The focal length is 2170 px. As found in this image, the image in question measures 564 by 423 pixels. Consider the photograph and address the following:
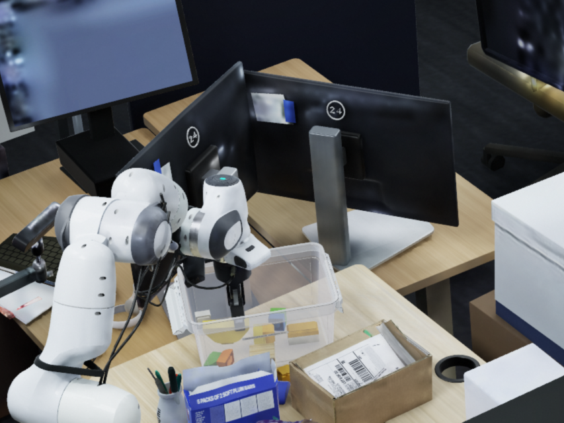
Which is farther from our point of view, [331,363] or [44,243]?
[44,243]

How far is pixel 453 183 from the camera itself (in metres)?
4.83

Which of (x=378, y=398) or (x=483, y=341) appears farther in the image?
(x=483, y=341)

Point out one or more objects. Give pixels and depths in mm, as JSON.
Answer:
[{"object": "desk monitor", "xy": [321, 135], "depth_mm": 4756}, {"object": "package", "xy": [353, 388], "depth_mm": 4267}]

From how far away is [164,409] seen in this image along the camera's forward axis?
4259 mm

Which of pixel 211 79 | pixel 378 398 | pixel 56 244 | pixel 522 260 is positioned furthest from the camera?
pixel 211 79

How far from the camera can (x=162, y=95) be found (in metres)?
5.72

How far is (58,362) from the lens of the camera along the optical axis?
3836mm

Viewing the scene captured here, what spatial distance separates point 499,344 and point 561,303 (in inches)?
11.90

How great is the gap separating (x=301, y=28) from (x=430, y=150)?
117.6 centimetres

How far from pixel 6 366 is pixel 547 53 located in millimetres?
1685

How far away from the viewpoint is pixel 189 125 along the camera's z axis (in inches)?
184.52

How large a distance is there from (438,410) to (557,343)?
46.5 cm

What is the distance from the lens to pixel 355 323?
179.99 inches

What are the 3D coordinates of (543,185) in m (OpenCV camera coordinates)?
(0.570, -0.057, 4.745)

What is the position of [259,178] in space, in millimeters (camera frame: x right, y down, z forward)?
(-52, -76, 5054)

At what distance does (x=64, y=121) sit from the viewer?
6308mm

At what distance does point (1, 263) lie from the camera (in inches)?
200.06
